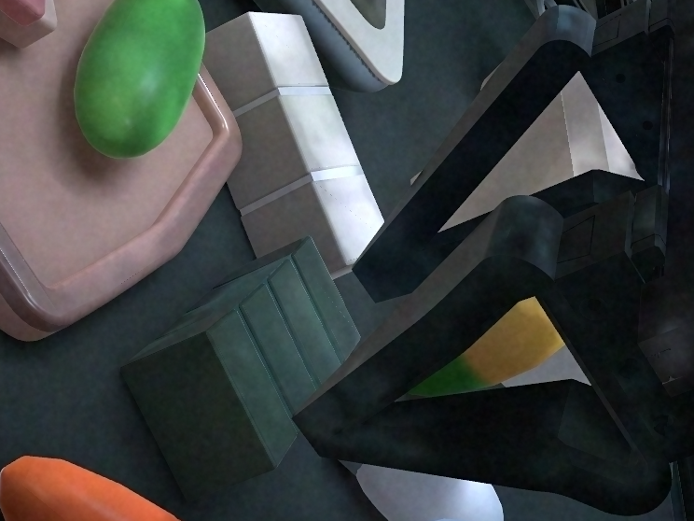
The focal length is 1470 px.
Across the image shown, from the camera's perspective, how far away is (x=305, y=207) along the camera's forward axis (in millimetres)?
481

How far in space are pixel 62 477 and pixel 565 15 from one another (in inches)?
5.83

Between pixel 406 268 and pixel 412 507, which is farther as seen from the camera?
pixel 412 507

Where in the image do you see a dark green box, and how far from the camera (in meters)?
[262, 318], 0.414 meters

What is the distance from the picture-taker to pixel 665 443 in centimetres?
23.8

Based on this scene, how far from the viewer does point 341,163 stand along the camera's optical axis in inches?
19.81

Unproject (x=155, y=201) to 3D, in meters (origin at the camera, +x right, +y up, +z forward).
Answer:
(-0.057, 0.017, 0.434)

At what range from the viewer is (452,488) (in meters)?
0.477

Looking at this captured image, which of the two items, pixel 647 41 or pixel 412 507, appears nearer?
pixel 647 41

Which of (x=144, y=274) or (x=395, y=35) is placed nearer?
(x=144, y=274)

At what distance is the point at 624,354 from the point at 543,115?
363 millimetres

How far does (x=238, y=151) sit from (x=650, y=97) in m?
0.204

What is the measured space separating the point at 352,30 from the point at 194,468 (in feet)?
0.706

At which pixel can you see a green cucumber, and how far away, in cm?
(134,60), 40.3 cm

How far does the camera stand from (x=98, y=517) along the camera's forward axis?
1.062ft

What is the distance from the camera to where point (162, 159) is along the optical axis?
1.466 feet

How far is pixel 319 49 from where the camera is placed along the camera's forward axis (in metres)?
0.557

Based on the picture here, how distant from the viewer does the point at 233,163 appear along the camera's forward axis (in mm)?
475

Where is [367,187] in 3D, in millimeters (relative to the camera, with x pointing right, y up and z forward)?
(7, 26, 513)
